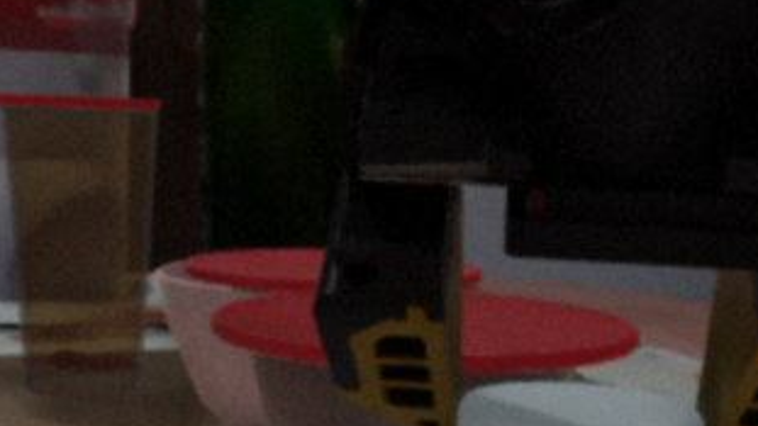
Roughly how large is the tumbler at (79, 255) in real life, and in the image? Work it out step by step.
Real size ≈ 13.9 cm
Edge pixels: (79, 107), (79, 399)
Apparent size = 399 − 107 = 292 px
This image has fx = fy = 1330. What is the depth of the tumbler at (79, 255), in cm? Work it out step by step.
Distance from the camera = focal length × real size / apparent size = 1330 × 13.9 / 292 = 63.3 cm
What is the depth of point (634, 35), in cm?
21.2
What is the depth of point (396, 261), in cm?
24.6
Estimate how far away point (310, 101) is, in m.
0.663
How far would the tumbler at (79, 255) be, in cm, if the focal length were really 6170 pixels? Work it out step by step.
Distance from the camera = focal length × real size / apparent size = 6170 × 13.9 / 292 = 293.7 cm
